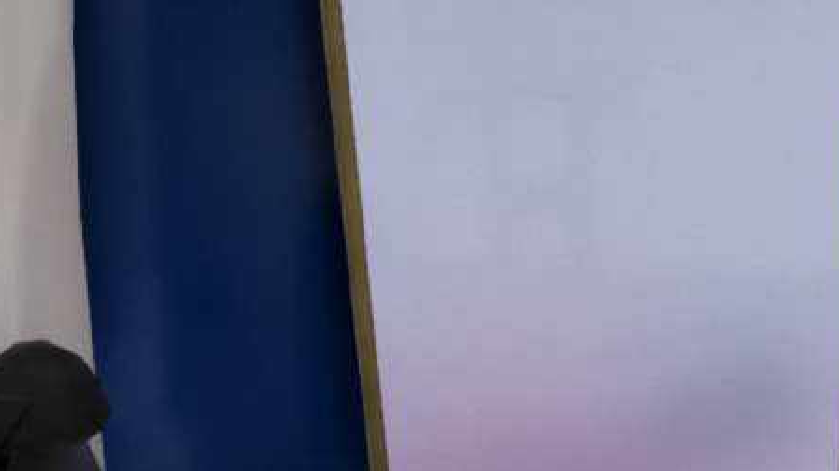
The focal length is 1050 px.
Is the point at column 354, row 49 left or right of the robot hand? Use a full sentence.
Compared with the jaws, the point at column 354, row 49 is off to the left.
Is the point at column 720, row 2 left or right of the robot hand? Use a full sentence.
Compared with the jaws, the point at column 720, row 2 is off to the right.
Is the point at column 808, row 470 left or right of the robot hand? Use a full sentence.
Compared with the jaws, the point at column 808, row 470 is off to the right.
What forward distance along the gripper's pointing direction separates the fingertips from the point at column 720, row 2? Use a full sentence.
To be level with the point at column 720, row 2, the gripper must still advance 45mm.
